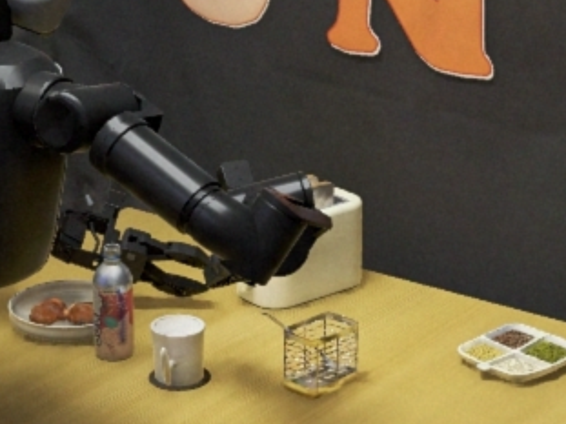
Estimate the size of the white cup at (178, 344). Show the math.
Actual span: about 11.7 cm
Edges: (178, 314), (178, 385)
Apparent span = 385 - 314 = 71 px
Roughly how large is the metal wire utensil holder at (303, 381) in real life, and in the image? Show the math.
Actual span: about 11.8 cm
Edges: (283, 354), (354, 354)
Apparent span = 354 - 283 = 71 px
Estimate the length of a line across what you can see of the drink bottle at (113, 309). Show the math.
Actual span: about 19.5 cm
Edges: (113, 244), (113, 361)
Apparent span = 361 - 244 = 117 px
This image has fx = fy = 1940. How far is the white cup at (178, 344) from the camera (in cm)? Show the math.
Depth = focal length * actual span / apparent span = 1940 * 11.7 / 71 = 319.7 cm
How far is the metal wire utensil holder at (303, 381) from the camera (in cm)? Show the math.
Depth = focal length * actual span / apparent span = 1940 * 11.8 / 71 = 322.4 cm
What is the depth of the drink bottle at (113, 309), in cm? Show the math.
Depth = focal length * actual span / apparent span = 1940 * 19.5 / 117 = 323.3 cm
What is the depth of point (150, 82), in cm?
394.5
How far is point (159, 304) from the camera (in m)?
3.419
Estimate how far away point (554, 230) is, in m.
3.484
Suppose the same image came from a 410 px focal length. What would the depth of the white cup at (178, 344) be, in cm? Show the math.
Depth = focal length * actual span / apparent span = 410 * 11.7 / 71 = 67.6 cm
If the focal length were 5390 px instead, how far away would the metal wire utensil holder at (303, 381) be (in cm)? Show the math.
Depth = focal length * actual span / apparent span = 5390 * 11.8 / 71 = 895.8 cm
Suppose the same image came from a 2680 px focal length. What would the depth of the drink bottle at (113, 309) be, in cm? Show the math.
Depth = focal length * actual span / apparent span = 2680 * 19.5 / 117 = 446.7 cm
